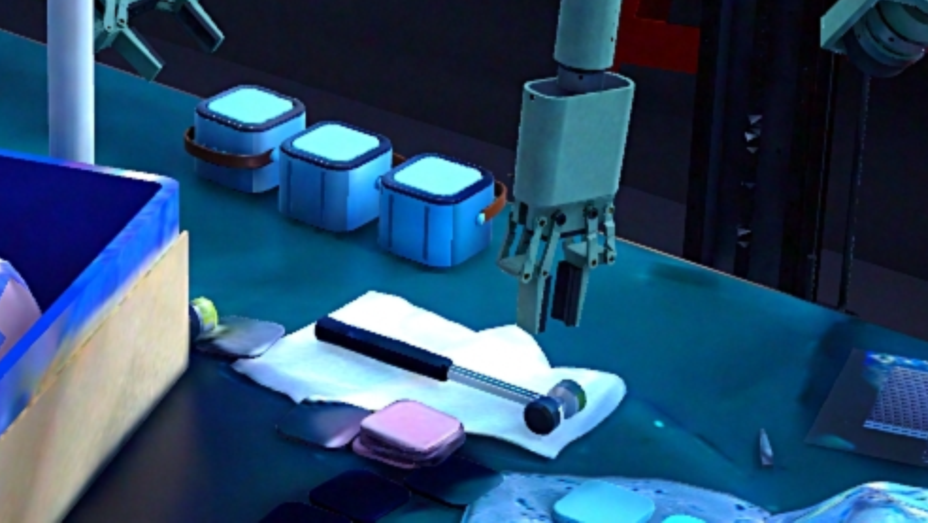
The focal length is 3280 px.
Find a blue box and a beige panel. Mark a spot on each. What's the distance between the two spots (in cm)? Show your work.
Blue box: pixel (432, 231), depth: about 292.8 cm
Beige panel: pixel (134, 367), depth: about 264.2 cm
Difference across the image: about 26.8 cm
Depth difference = 292.8 - 264.2 = 28.6 cm
Distance = sqrt(difference across the image^2 + depth difference^2) = sqrt(26.8^2 + 28.6^2) = 39.2 cm
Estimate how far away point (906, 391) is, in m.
2.753
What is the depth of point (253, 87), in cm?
313.3
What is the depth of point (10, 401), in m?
2.407
